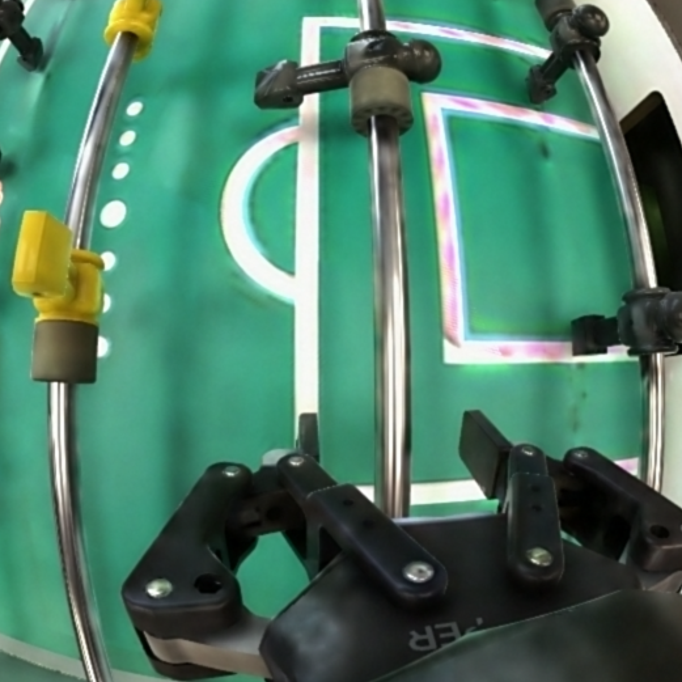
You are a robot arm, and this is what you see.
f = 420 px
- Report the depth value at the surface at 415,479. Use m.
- 0.242m
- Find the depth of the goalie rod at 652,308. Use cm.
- 17.1cm
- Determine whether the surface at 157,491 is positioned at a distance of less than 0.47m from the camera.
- Yes
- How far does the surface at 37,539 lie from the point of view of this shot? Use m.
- 0.218m
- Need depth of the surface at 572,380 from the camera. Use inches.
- 10.1in
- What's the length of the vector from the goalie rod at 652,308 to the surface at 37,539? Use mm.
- 410mm
